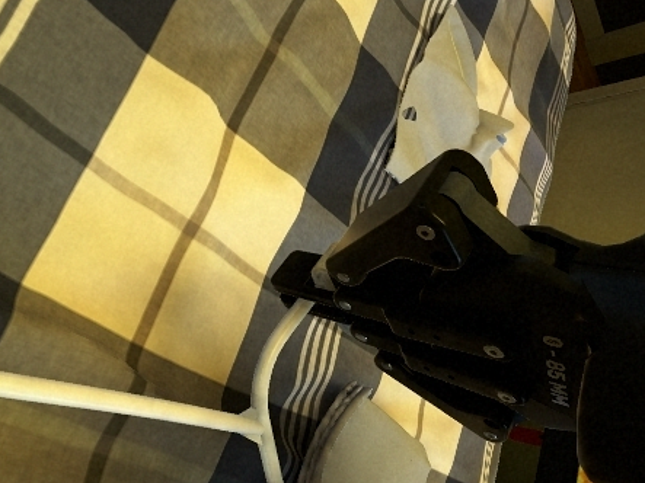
<question>What's the spatial distance between point 613,464 and the crumpled grey cloth located at 430,82? In cm, please.</question>
<answer>44</answer>
<question>Which is closest to the camera between point 388,83 and point 296,26?</question>
<answer>point 296,26</answer>
<question>Tell me the distance between the camera and the crumpled grey cloth located at 430,82. In cm, please.</question>
<answer>52</answer>
<question>what is distance of point 444,54 to the camera
In cm, please.</question>
<answer>52</answer>
